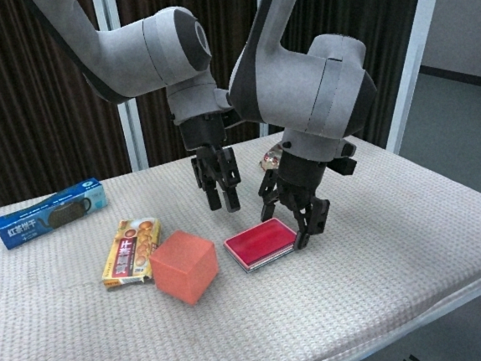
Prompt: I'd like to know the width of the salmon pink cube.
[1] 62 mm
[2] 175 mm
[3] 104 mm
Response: [3]

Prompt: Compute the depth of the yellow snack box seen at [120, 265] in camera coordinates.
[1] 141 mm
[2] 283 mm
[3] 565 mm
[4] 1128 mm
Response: [3]

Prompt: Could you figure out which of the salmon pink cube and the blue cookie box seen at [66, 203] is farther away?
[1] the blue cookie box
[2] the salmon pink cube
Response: [1]

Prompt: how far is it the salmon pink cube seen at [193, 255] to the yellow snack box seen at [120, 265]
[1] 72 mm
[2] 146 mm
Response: [2]

